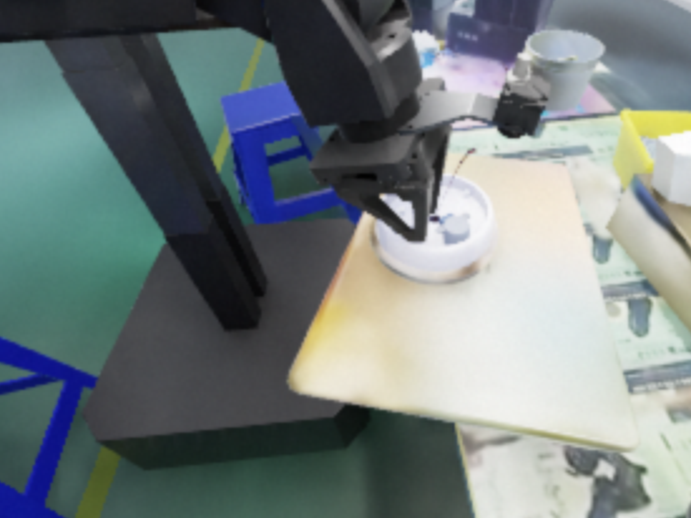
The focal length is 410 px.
Please report the distance between the lens and the dark case at x=498, y=3.
Options: 67.1cm | 136.6cm | 278.0cm | 33.0cm
67.1cm
Tell me if the point at x=596, y=109 is nearer to the camera than 100cm.
Options: Yes | No
Yes
Please tell me the depth of the point at x=207, y=295 as seen from the camera.
Options: 38.8cm | 62.5cm | 24.2cm | 100.4cm
100.4cm
